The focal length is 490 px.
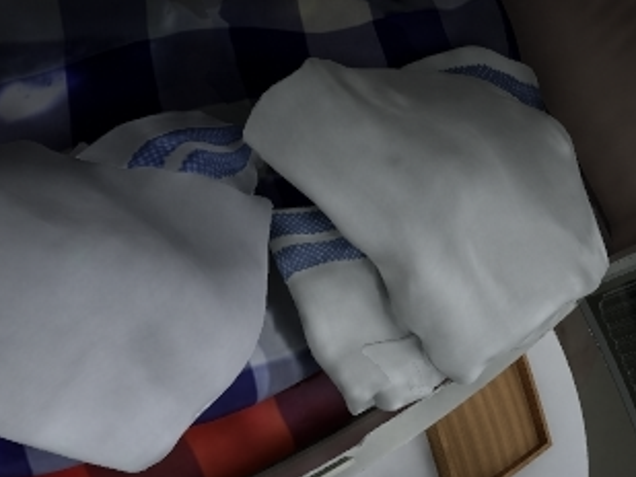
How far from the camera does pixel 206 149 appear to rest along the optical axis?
168mm

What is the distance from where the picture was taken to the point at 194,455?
16.9 centimetres

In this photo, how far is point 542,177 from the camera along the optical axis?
0.701 feet

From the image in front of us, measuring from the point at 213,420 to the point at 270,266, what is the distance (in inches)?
2.69

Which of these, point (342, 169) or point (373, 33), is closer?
point (342, 169)

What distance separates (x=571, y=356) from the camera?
5.750ft

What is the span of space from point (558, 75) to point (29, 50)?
29.7 centimetres

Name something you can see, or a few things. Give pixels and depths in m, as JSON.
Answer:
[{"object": "white cloth", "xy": [398, 297], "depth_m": 0.180}, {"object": "wooden tray", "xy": [527, 389], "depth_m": 0.611}]

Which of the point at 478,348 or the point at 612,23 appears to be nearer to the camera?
the point at 478,348

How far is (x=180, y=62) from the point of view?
8.69 inches

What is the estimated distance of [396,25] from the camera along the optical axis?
0.262 m

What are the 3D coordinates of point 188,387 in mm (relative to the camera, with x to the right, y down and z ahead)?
(-34, 41, 125)

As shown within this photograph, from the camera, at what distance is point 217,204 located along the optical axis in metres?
0.159

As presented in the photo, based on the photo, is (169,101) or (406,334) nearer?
(406,334)

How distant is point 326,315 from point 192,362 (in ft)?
0.205

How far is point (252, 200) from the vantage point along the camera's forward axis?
0.556ft

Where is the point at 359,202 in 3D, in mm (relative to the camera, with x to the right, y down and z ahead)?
(13, -11, 158)
